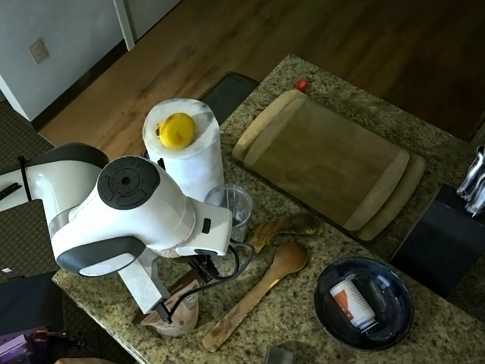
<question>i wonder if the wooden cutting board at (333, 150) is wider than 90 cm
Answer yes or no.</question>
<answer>No</answer>
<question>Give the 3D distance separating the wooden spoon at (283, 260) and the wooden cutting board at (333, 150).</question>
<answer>Approximately 38.3 cm</answer>
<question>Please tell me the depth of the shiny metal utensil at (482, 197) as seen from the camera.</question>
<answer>Approximately 92.8 cm</answer>
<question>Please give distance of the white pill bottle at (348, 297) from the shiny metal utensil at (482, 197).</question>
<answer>Approximately 31.8 cm</answer>
